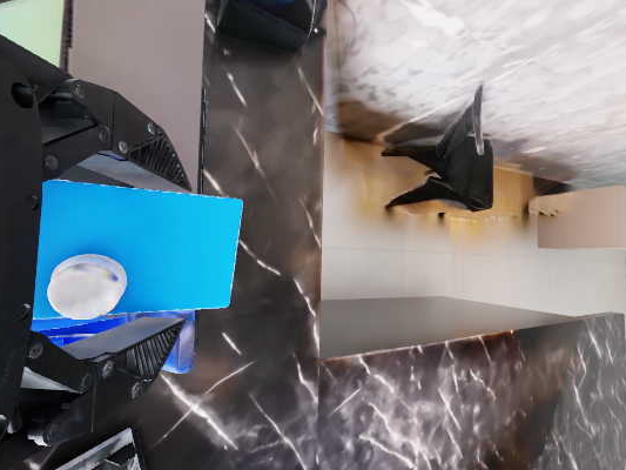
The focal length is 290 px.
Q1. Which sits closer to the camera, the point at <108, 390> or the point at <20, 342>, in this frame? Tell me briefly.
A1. The point at <20, 342>.

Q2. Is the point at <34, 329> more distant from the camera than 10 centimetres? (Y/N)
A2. Y

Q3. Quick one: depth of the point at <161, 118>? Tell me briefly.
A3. Approximately 21.5 centimetres.

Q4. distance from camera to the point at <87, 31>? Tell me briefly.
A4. Somewhere near 16.5 centimetres.

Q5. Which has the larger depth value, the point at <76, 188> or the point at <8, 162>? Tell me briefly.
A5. the point at <76, 188>

